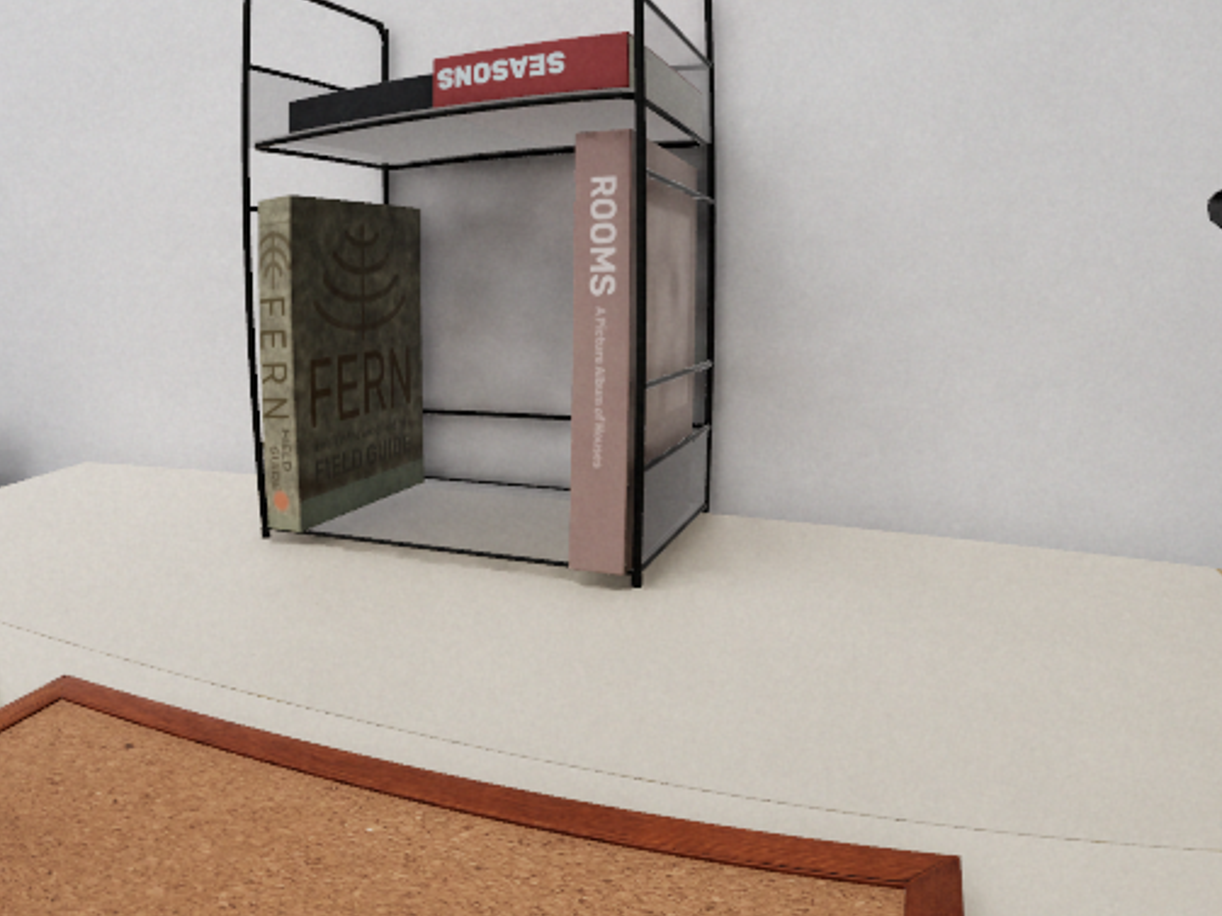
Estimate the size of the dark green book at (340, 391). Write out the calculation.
True span ≈ 24.8 cm
Edges: (337, 199), (343, 514)
Span in the image = √((343 − 337)² + (514 − 199)²) = 315 px
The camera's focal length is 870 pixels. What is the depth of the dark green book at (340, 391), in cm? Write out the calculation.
Depth = focal length × true span ÷ span in the image = 870 × 24.8 ÷ 315 = 68.5 cm
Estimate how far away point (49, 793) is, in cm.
28.9
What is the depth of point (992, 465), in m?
0.61
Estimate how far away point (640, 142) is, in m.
0.46
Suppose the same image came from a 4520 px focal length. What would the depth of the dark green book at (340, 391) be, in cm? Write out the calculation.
Depth = focal length × true span ÷ span in the image = 4520 × 24.8 ÷ 315 = 355.9 cm
